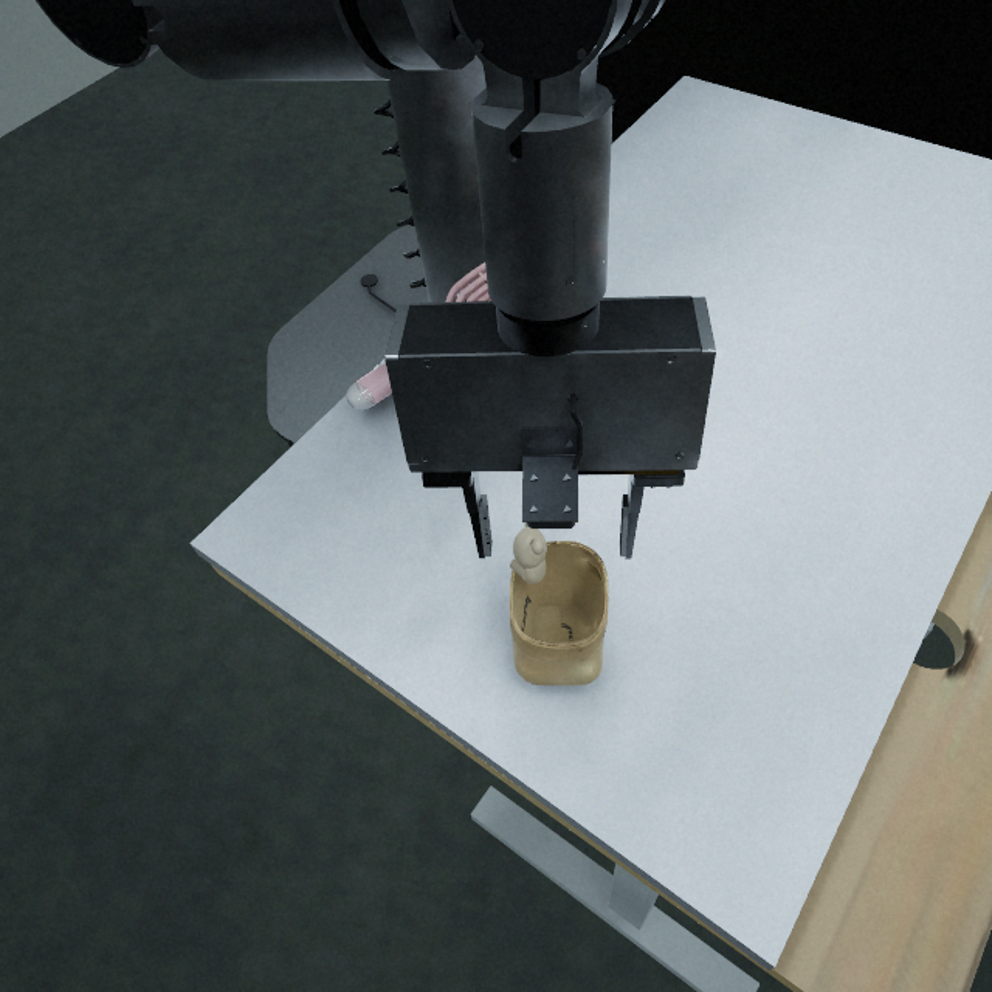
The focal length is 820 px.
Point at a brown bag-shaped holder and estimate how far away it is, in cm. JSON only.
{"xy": [546, 594], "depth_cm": 57.6}
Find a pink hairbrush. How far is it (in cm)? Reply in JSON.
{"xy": [380, 386], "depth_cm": 68.9}
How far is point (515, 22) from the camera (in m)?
0.276
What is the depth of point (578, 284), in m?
0.331
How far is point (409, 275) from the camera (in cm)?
131.4
